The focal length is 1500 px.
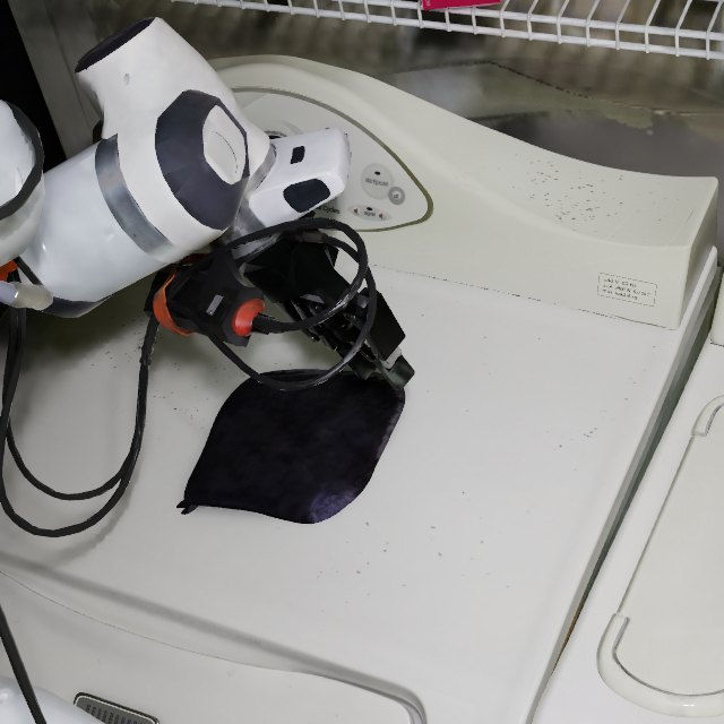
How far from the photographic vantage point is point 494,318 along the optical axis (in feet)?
4.794

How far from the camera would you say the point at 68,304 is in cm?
102.4

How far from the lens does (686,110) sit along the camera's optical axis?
1686mm

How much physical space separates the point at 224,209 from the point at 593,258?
0.537 metres

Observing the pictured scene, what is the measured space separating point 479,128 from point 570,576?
0.484 m

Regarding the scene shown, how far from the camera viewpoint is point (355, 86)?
1.495 meters

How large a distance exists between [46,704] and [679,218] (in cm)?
80.2

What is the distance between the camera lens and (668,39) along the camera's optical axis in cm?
162.6

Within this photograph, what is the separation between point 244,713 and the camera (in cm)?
125.3

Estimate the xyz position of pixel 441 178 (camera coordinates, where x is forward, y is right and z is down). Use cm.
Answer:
(146.1, 7.8, -17.9)

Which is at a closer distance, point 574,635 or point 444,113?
point 574,635

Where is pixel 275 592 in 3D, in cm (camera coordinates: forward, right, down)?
(128.5, -7.4, 19.7)

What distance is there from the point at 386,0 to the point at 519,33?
0.403 ft

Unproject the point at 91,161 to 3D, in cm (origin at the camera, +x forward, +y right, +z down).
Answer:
(98.7, -17.8, -13.2)

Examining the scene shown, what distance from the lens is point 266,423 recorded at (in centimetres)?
139.6

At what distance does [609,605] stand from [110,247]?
0.513 metres

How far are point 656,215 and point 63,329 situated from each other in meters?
0.608

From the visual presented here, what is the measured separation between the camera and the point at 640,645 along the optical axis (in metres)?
1.181

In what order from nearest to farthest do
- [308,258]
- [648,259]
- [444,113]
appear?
1. [308,258]
2. [648,259]
3. [444,113]

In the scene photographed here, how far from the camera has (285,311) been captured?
121.8cm

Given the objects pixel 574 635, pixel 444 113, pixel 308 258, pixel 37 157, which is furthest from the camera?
pixel 444 113

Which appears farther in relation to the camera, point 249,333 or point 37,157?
point 249,333

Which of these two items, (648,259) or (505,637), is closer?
(505,637)
